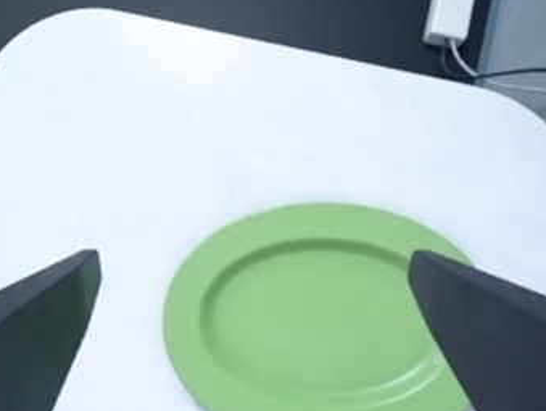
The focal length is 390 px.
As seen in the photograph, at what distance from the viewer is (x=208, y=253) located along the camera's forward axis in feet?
0.920

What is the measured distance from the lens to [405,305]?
29.7cm

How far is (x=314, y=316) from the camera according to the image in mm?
293

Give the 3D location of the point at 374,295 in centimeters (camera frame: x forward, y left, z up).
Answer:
(29.7, -7.2, -6.6)

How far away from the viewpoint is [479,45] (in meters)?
0.697

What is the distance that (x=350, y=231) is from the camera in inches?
11.44

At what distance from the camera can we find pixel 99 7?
2.187 feet

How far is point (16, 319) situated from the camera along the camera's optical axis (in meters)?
0.066

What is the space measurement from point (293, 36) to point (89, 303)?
2.200ft

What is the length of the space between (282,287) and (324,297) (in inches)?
1.22

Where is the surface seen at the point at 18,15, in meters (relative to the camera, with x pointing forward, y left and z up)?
(0.656, 0.464, 0.346)

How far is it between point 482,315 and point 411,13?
0.728m

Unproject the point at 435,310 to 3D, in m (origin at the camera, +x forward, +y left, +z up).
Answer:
(0.103, -0.039, -0.026)

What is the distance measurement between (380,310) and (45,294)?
260 millimetres

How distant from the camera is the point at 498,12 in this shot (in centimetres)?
67.2

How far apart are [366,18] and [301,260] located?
55.3 cm

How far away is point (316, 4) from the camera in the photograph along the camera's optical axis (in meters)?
0.691
